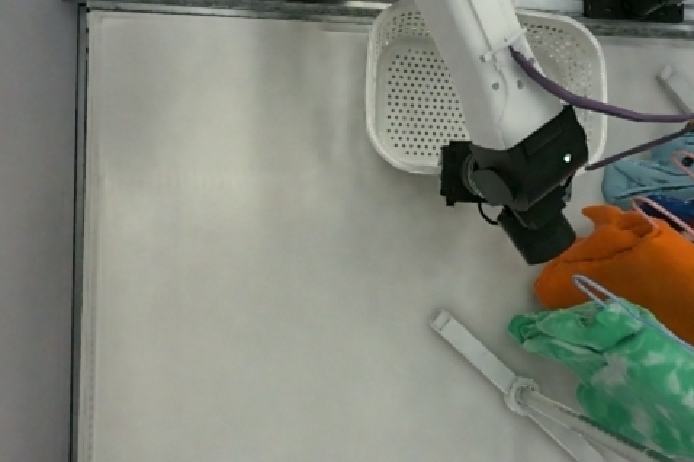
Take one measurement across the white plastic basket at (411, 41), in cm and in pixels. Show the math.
True span ≈ 22.6 cm
Edges: (379, 14), (432, 174)
Span in pixels = √((432 − 379)² + (174 − 14)²) = 169 px
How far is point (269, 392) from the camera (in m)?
0.63
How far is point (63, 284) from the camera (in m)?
0.64
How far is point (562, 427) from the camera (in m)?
0.68
